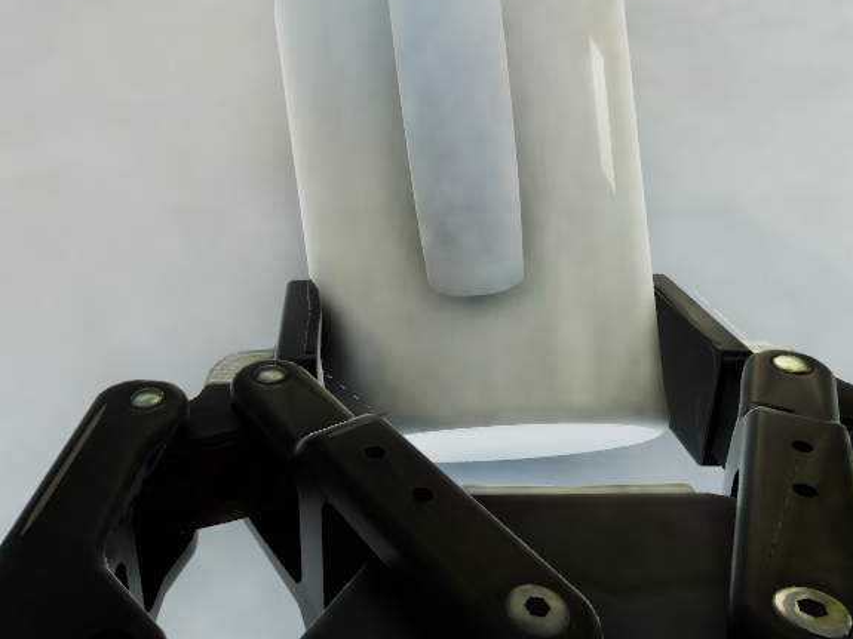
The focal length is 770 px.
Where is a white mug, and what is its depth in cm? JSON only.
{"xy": [484, 220], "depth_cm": 11.4}
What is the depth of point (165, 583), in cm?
11.0
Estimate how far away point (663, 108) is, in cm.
22.5
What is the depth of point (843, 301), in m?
0.196
